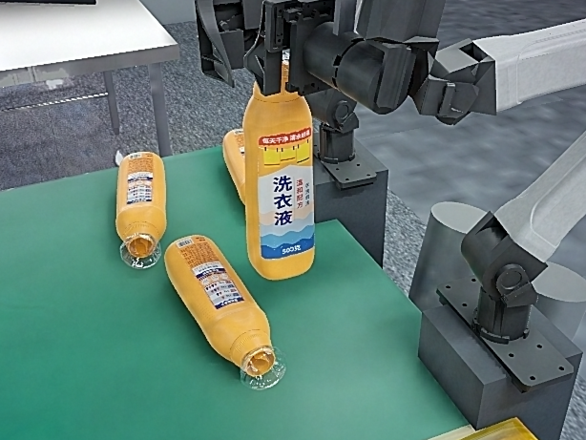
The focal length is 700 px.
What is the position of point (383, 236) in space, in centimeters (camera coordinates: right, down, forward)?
(16.9, 3.0, 131.6)

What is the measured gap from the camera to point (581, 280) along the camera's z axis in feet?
3.58

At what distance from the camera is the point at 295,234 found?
0.89m

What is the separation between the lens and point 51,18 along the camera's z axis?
2.25 m

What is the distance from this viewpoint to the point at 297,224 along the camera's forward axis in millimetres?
879

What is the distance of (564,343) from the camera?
2.821 ft

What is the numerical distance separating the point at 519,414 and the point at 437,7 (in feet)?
1.69

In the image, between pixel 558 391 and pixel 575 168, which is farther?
pixel 558 391

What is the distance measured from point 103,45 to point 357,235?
1113 mm

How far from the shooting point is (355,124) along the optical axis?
3.963ft

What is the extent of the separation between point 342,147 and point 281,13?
1.826 ft

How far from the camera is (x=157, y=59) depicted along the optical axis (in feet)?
6.59

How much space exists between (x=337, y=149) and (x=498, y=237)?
48.0cm

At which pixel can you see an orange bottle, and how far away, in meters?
(188, 274), 1.018 meters

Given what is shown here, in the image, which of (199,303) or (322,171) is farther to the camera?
(322,171)

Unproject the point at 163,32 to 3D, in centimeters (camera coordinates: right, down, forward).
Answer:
(-38.7, -56.0, 209.7)

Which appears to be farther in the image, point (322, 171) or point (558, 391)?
point (322, 171)

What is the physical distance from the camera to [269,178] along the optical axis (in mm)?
837
